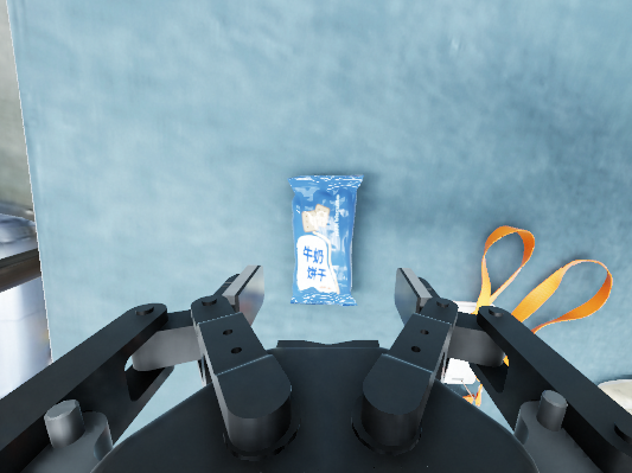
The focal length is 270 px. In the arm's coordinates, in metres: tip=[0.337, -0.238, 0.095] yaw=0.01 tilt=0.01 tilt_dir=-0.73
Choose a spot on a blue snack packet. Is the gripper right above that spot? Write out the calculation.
Blue snack packet: pixel (329, 248)
Where the gripper would land: (331, 245)
Offset right in the picture ≈ -0.002 m
Offset up in the picture ≈ -0.003 m
Picture right, in the arm's axes = (cos(yaw), sin(yaw)) = (cos(0.01), sin(0.01)) = (1.000, 0.010)
Picture up, in the arm's axes = (-sin(yaw), cos(yaw)) = (-0.010, 1.000)
Move = offset right × picture right + offset up × picture up = -0.002 × (1.000, 0.010) + (-0.003) × (-0.010, 1.000) = (-0.002, -0.003) m
Goal = tip + move = (0.337, -0.238) + (-0.002, -0.003) = (0.335, -0.241) m
Length of the move = √((-0.002)² + (-0.003)²) = 0.004 m
Lined up (within 0.02 m)? 0.004 < 0.02, so yes
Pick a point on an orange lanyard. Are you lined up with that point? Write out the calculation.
Orange lanyard: pixel (519, 313)
Where the gripper would land: (331, 245)
Offset right in the picture ≈ 0.192 m
Offset up in the picture ≈ -0.077 m
Picture right, in the arm's axes = (cos(yaw), sin(yaw)) = (cos(0.01), sin(0.01)) = (1.000, 0.010)
Picture up, in the arm's axes = (-sin(yaw), cos(yaw)) = (-0.010, 1.000)
Move = offset right × picture right + offset up × picture up = 0.192 × (1.000, 0.010) + (-0.077) × (-0.010, 1.000) = (0.193, -0.075) m
Goal = tip + move = (0.337, -0.238) + (0.193, -0.075) = (0.530, -0.313) m
Length of the move = √(0.193² + (-0.075)²) = 0.207 m
Lined up (within 0.02 m)? 0.207 ≥ 0.02, so no
